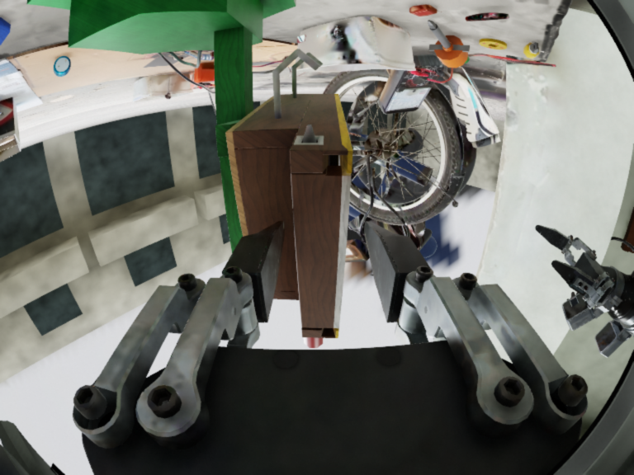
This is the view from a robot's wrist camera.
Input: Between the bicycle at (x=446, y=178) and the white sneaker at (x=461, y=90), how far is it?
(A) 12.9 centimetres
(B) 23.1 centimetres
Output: B
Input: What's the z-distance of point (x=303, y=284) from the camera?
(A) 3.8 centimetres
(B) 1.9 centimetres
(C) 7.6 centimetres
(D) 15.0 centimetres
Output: D
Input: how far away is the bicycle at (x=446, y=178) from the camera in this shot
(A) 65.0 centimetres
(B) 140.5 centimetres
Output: A
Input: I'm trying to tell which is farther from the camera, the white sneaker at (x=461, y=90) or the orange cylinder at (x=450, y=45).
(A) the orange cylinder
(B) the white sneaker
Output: B
